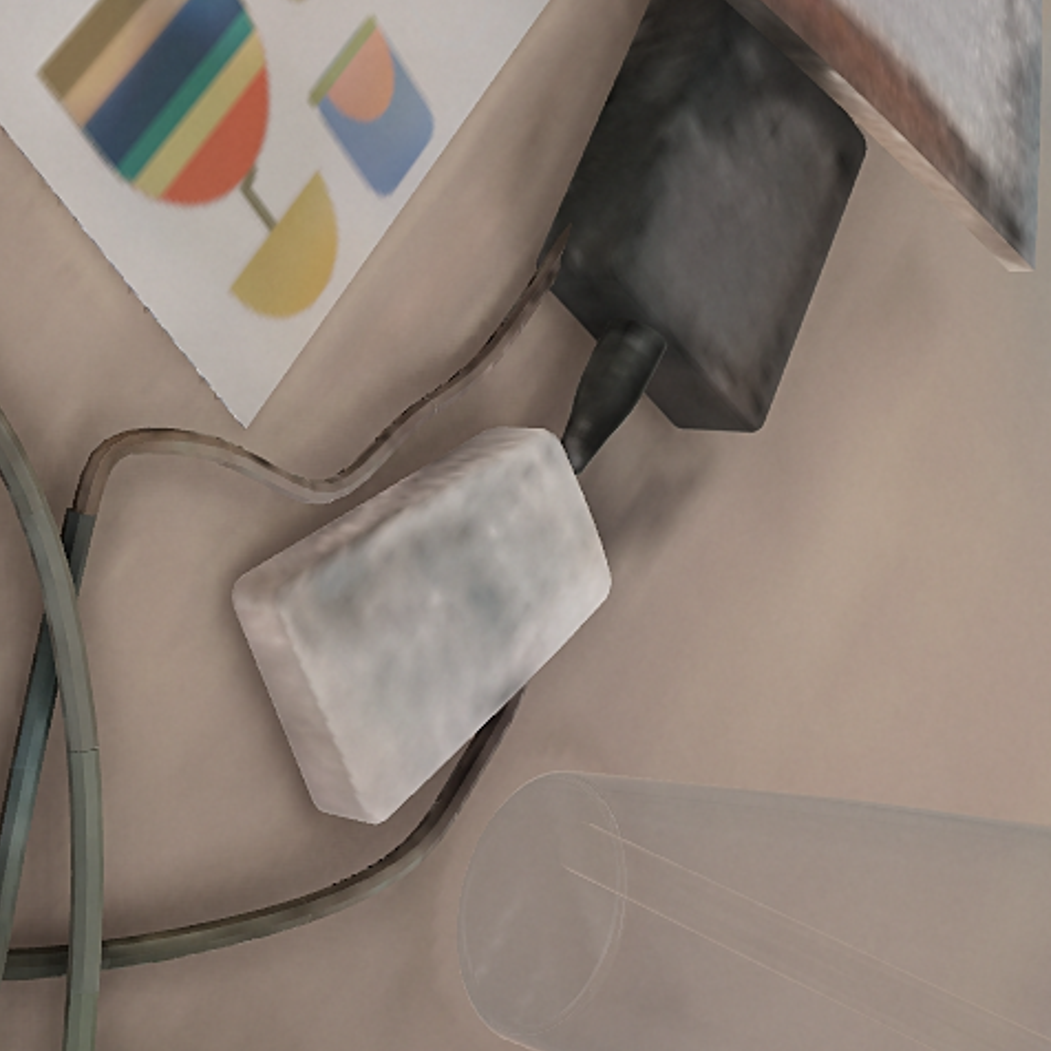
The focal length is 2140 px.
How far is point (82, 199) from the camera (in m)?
0.429
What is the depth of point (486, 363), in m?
0.514
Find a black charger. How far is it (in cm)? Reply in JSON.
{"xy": [705, 288], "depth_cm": 54.5}
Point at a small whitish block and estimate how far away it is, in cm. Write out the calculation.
Position in the image: (400, 689)
Opposite edges: (364, 501), (492, 715)
Apparent size = √((492 − 364)² + (715 − 501)²) = 249 px
True size ≈ 6.0 cm
Depth = focal length × true size / apparent size = 2140 × 6.0 / 249 = 51.6 cm
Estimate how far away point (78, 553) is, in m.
0.423
